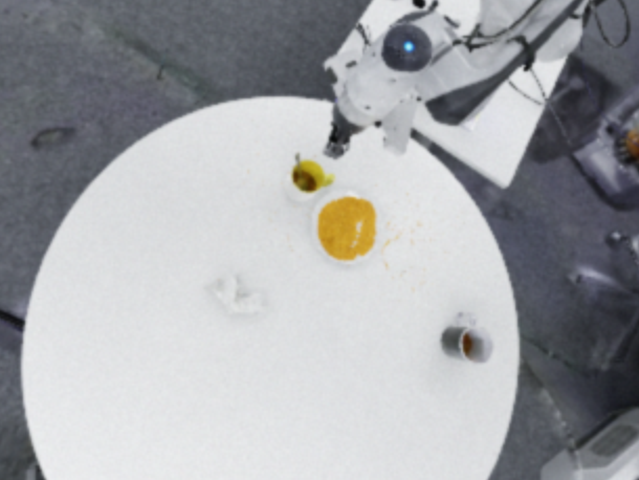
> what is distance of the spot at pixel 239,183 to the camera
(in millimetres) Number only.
1124
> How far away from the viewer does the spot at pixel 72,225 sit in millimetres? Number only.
1018
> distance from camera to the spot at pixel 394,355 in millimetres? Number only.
1162
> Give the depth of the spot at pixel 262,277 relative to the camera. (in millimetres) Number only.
1107
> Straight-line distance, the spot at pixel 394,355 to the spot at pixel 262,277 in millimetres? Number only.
383
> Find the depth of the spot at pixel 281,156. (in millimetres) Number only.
1161
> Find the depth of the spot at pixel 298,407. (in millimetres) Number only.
1088
